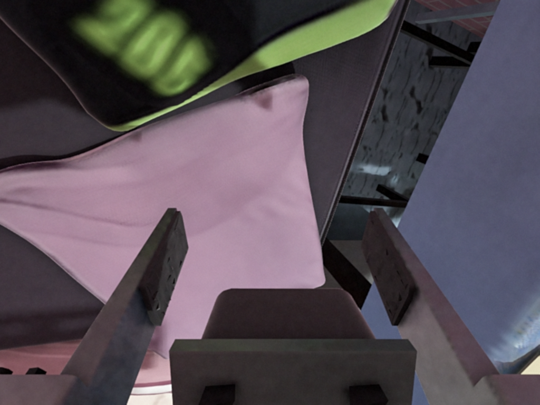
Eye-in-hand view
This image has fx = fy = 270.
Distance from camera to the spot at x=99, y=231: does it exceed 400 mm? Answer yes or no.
No
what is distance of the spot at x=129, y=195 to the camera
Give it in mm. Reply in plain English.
192 mm.
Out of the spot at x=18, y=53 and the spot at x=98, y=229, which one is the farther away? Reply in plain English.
The spot at x=98, y=229 is further away.
